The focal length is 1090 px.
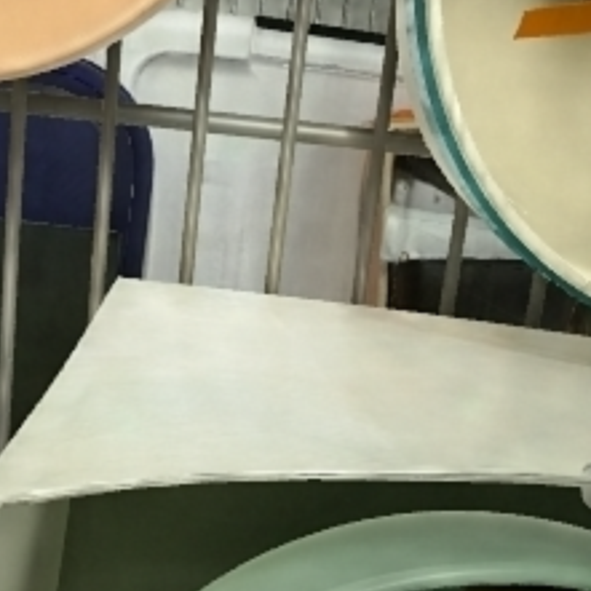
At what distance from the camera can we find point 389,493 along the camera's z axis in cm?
17.4

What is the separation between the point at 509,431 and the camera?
13.5 cm

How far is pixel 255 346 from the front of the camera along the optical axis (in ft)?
0.61

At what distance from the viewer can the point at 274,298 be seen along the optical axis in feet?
0.80

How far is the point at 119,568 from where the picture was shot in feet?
0.57

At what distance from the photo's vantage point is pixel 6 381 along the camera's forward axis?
249 millimetres

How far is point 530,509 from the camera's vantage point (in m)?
0.18

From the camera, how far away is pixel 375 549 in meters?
0.13
